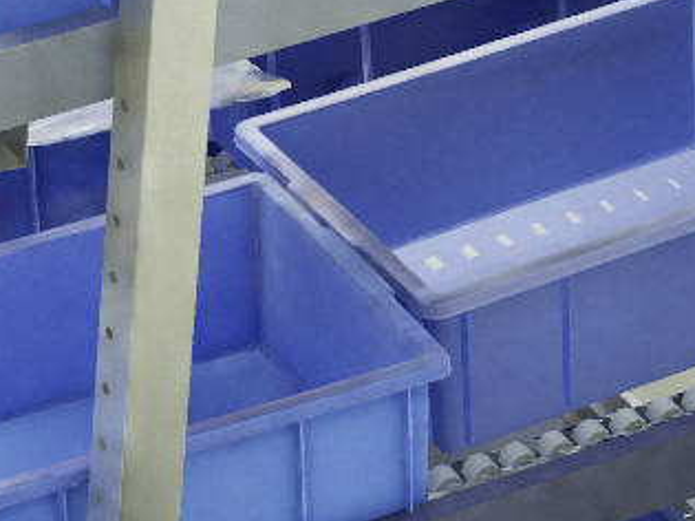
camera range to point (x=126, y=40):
3.87 meters.
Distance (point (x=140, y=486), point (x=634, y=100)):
0.90 meters.
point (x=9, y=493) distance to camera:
4.08 meters.
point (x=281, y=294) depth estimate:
4.49 meters.
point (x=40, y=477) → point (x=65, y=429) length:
0.36 meters.
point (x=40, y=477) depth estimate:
4.09 meters.
